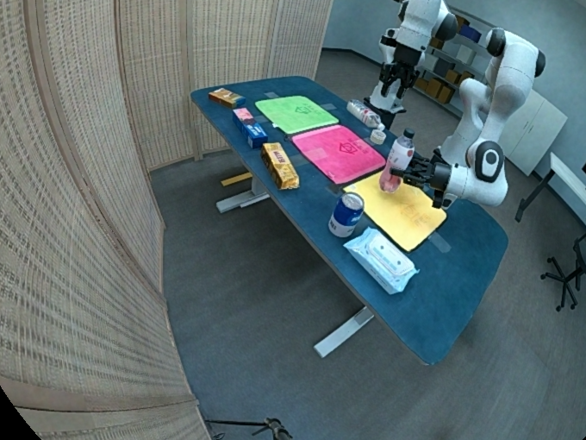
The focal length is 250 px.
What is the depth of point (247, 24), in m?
1.235
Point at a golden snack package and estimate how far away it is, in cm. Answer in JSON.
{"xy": [269, 156], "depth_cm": 73.6}
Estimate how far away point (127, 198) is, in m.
0.746
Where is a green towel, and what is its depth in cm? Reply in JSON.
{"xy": [283, 119], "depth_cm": 99.2}
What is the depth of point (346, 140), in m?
0.973
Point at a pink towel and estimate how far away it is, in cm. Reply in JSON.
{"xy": [361, 159], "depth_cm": 90.4}
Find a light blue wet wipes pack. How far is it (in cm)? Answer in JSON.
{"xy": [383, 262], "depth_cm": 53.5}
